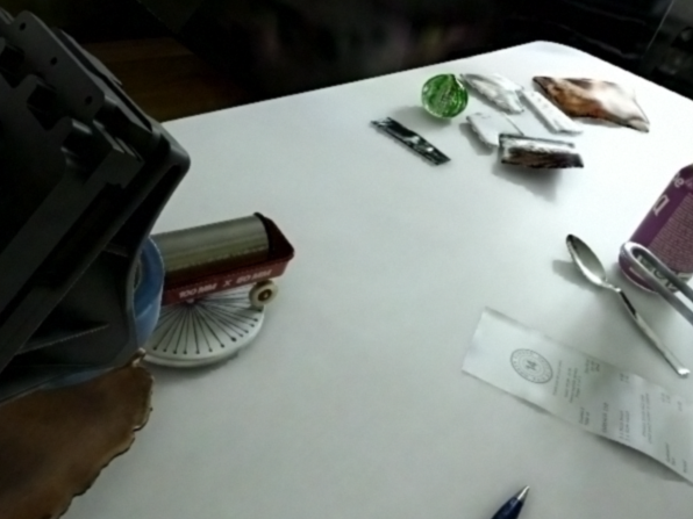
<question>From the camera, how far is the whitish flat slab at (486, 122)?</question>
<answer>~718 millimetres</answer>
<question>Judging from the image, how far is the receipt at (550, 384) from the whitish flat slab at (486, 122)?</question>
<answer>~434 millimetres</answer>
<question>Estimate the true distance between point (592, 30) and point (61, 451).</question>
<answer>~1668 millimetres</answer>
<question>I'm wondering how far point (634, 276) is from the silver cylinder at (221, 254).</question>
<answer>~397 millimetres</answer>
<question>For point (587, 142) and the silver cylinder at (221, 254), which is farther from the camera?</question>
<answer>point (587, 142)</answer>
